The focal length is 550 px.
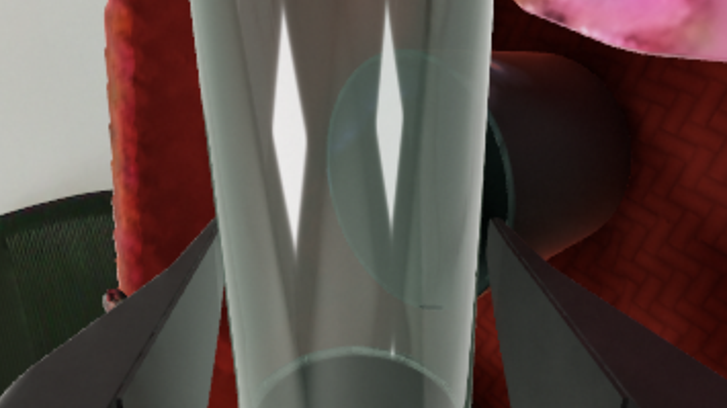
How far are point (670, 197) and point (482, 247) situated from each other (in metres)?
0.076

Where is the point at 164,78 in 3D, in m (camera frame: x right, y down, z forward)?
(-0.074, -0.047, 0.199)

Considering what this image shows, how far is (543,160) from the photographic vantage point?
17.5 centimetres

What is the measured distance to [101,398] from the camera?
0.089m

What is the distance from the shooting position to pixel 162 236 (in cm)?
22.6

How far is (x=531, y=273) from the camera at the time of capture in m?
0.130

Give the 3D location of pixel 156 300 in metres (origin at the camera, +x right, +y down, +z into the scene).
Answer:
(-0.043, 0.020, 0.115)

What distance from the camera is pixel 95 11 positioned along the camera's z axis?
44.85 inches

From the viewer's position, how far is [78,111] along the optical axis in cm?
104.5

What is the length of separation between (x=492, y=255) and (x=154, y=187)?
0.134m

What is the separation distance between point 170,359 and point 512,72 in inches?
5.50

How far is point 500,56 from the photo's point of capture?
0.199 meters

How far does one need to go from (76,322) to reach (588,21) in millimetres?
886

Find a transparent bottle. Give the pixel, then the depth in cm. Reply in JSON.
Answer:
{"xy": [363, 204], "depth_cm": 11.9}

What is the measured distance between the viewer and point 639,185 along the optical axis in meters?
0.219
